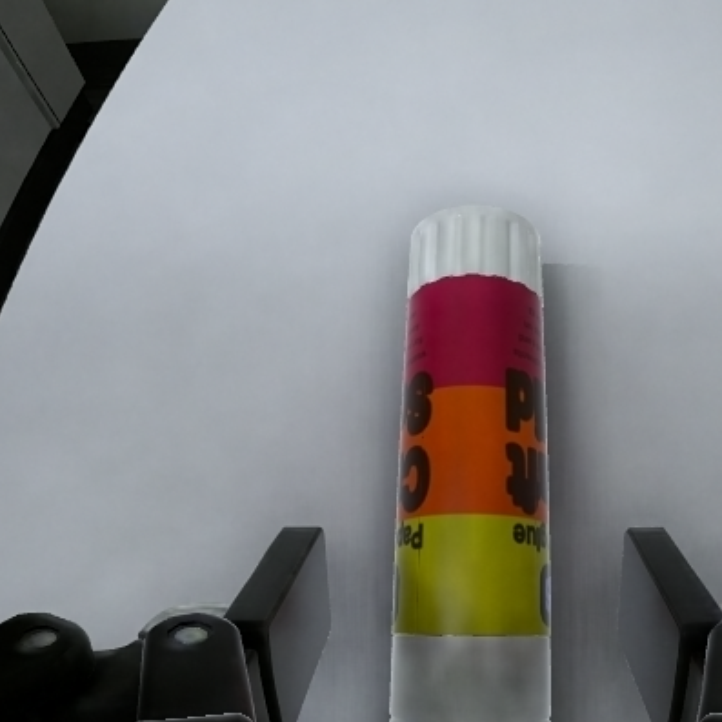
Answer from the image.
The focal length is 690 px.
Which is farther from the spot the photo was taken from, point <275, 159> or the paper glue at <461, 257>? Point <275, 159>.
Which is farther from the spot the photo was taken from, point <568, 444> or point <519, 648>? Point <568, 444>.
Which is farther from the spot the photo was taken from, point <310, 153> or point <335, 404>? Point <310, 153>.
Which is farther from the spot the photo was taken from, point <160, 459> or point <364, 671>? Point <160, 459>.
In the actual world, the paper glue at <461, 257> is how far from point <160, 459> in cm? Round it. 8 cm.
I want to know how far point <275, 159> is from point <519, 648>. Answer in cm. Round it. 15 cm.
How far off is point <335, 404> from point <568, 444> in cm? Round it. 5 cm.
